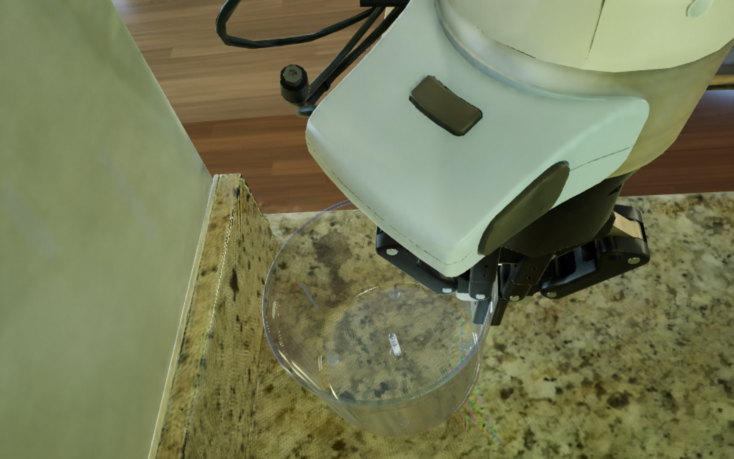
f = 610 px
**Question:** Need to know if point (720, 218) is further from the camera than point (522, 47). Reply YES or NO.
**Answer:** YES.

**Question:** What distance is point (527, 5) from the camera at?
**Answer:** About 5.7 in.

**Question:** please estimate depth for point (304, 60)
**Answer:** About 81.7 in.

